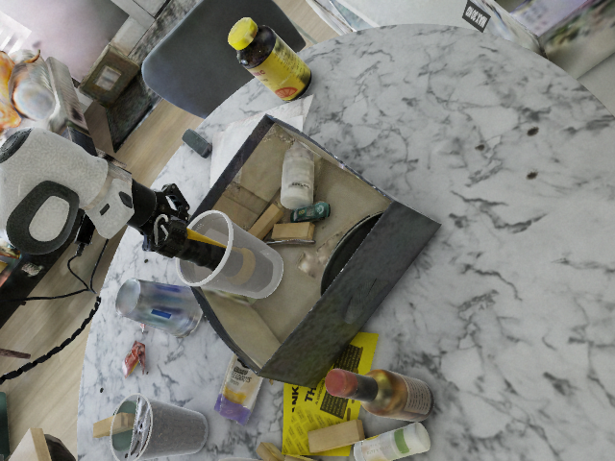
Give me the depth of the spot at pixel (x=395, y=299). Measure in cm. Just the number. 65.3
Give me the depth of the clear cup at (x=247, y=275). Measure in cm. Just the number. 71.7
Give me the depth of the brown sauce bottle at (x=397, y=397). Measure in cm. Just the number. 50.2
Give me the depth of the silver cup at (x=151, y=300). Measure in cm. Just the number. 80.2
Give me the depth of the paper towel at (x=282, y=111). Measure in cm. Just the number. 93.4
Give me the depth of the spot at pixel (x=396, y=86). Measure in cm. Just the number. 78.7
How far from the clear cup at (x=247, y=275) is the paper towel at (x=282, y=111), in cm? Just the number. 36.8
